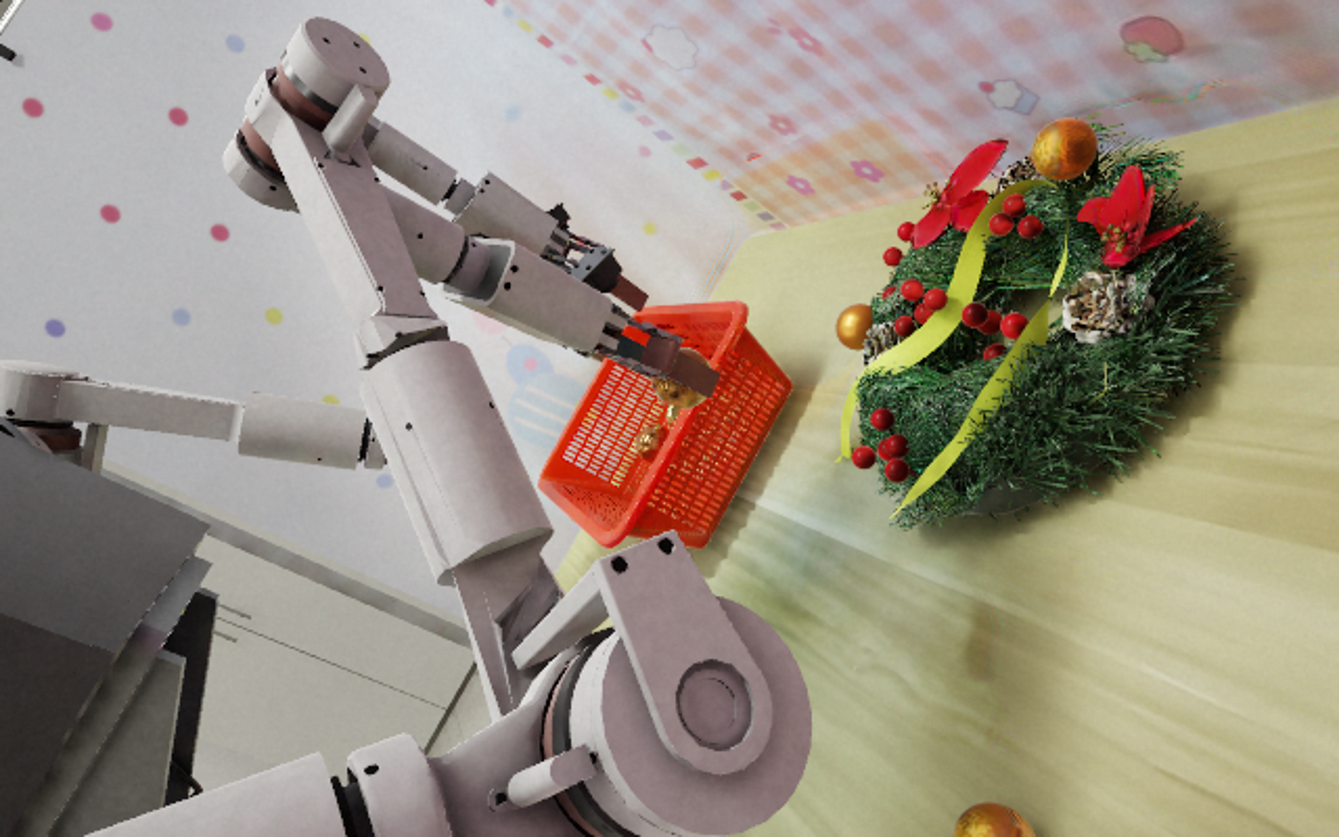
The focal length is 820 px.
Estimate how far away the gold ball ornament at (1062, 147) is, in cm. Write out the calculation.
Physical size: about 3.8 cm
Endpoints: (1043, 127), (1085, 170)
Size in the image = sqrt((1085 - 1043)^2 + (170 - 127)^2) = 60 px
Depth = focal length * physical size / size in the image = 820 * 3.8 / 60 = 51.9 cm
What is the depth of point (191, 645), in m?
0.549
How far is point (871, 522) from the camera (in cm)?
63.8
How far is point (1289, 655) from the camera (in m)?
0.355
